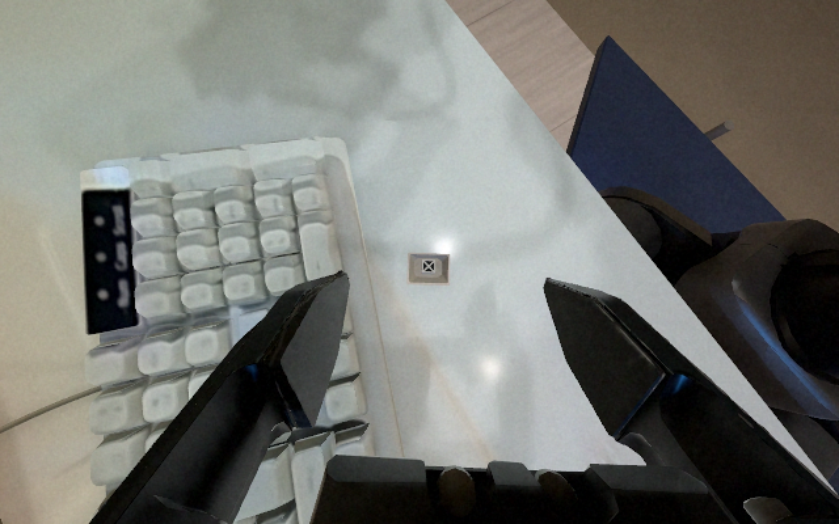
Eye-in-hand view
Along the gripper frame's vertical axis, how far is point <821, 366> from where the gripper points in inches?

You need 3.3 in down.

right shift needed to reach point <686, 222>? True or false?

true

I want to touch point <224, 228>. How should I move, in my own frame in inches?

Move 4.2 in left, 0.5 in up and 0.9 in forward.

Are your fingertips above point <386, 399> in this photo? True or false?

True.

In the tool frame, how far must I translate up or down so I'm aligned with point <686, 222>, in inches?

The up/down move of the end effector in its own frame that lines it up with point <686, 222> is 1.0 in down.

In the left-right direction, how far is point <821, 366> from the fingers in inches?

Roughly 10.1 in right for point <821, 366>.

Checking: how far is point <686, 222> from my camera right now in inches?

Its depth is about 9.1 in.

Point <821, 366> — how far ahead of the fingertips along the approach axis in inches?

About 1.1 in along the axis.

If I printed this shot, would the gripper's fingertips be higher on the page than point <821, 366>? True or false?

True.

